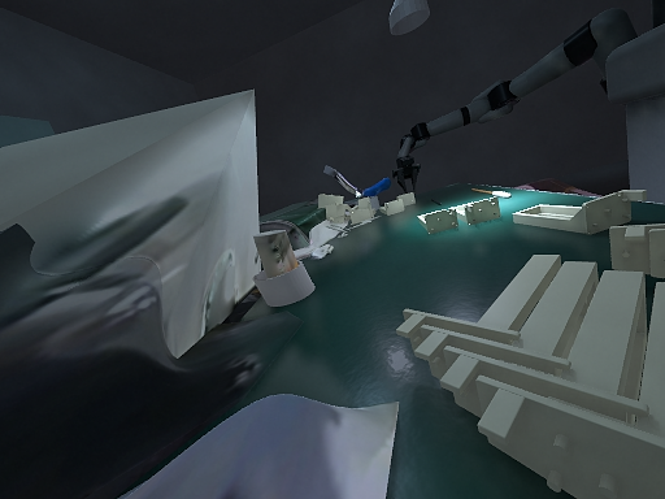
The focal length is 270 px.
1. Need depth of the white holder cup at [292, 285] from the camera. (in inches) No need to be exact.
Approx. 17 in
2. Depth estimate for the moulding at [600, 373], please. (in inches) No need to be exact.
Approx. 5 in
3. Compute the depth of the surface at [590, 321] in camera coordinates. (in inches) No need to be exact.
Approx. 6 in
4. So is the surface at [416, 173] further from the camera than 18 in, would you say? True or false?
True
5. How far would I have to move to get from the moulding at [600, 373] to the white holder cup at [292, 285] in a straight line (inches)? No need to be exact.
Approx. 14 in
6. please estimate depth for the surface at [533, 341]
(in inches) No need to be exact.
Approx. 6 in
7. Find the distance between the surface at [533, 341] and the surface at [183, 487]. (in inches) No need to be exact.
Approx. 7 in
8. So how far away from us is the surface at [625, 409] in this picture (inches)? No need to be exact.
Approx. 4 in
